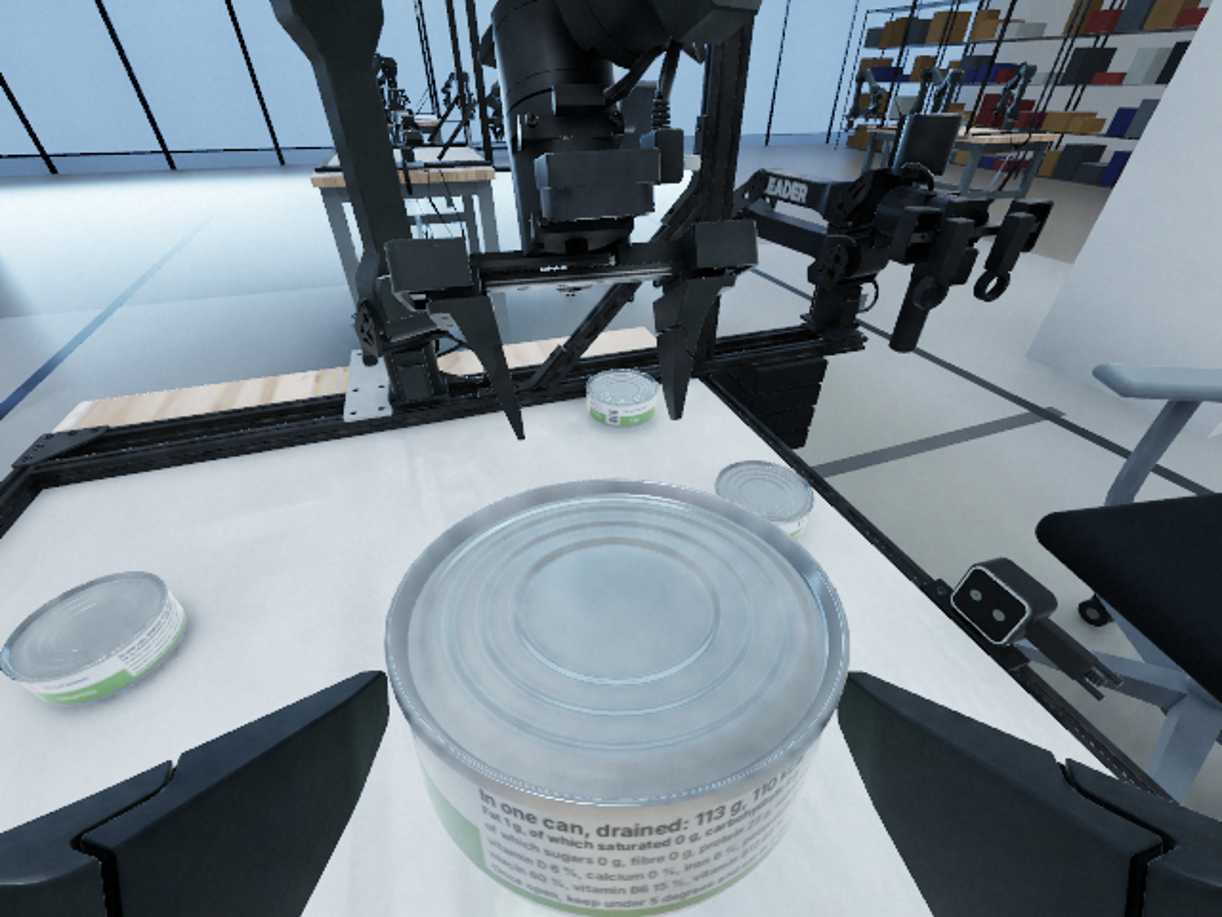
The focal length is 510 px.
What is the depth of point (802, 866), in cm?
26.2
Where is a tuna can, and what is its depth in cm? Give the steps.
Location: (610, 644)
Edges: (418, 763), (847, 620)
Size in the image = √((847 - 418)² + (763 - 620)²) = 452 px
Physical size ≈ 7.6 cm
Distance = focal length · physical size / size in the image = 510 · 7.6 / 452 = 8.6 cm
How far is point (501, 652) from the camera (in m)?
0.090
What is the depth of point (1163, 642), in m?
0.779
